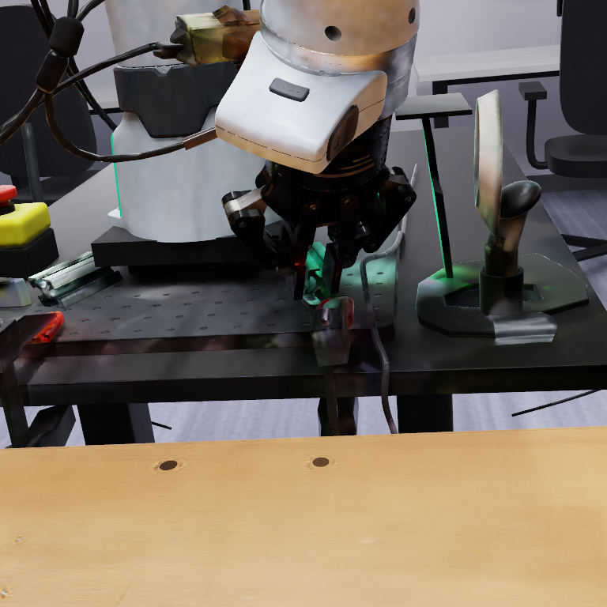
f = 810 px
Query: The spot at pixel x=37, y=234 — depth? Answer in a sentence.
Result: The spot at pixel x=37, y=234 lies at roughly 0.807 m from the camera.
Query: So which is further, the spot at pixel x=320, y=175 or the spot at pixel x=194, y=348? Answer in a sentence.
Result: Comparing how far the spot at pixel x=320, y=175 and the spot at pixel x=194, y=348 are from the camera, the farther is the spot at pixel x=194, y=348.
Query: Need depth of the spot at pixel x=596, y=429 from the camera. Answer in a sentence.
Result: From the viewpoint of this photo, the spot at pixel x=596, y=429 is 0.416 m away.
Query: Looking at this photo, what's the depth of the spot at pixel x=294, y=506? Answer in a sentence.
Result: The spot at pixel x=294, y=506 appears at a camera distance of 0.379 m.
